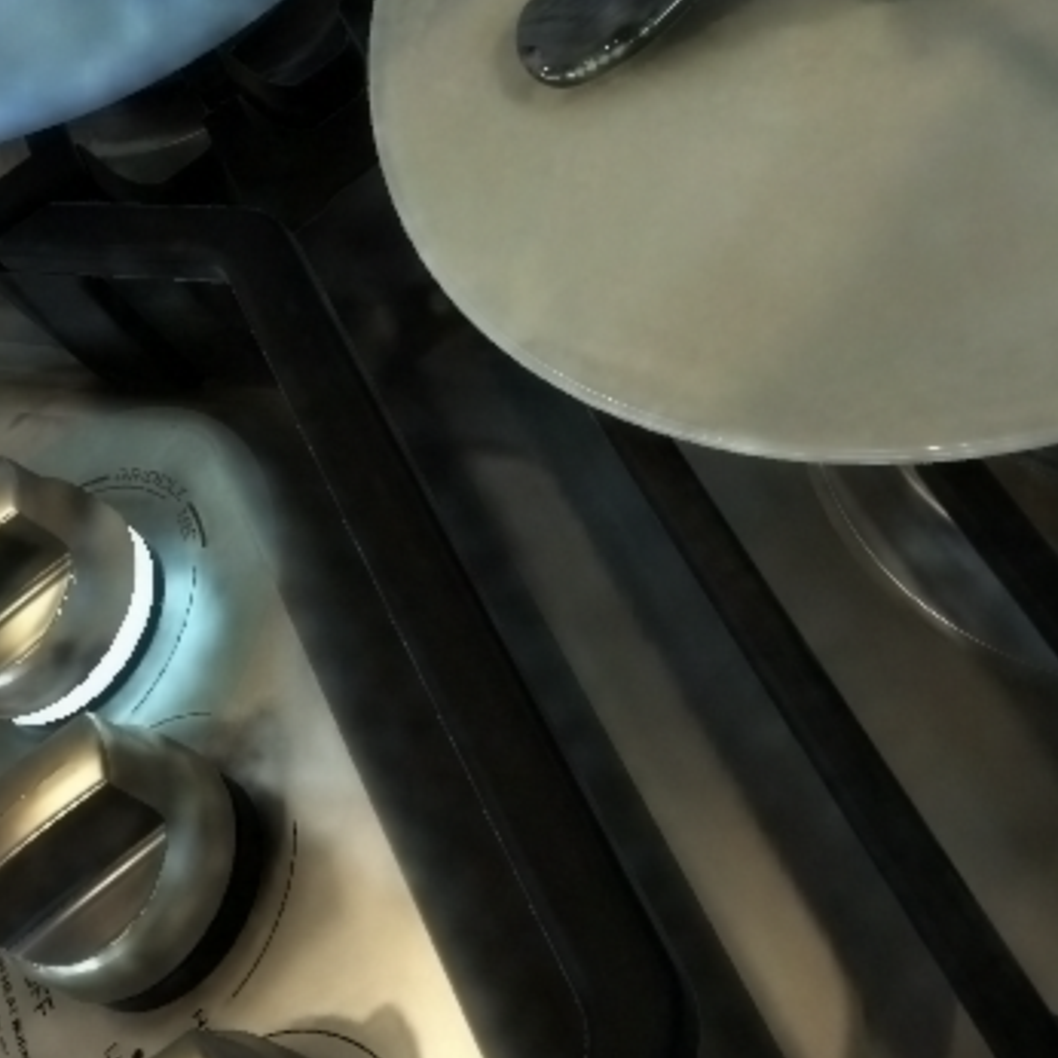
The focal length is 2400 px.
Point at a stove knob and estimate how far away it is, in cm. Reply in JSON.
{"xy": [56, 894], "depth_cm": 37.7}
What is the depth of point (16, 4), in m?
0.45
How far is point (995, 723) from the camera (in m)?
0.39
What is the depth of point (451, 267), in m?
0.36
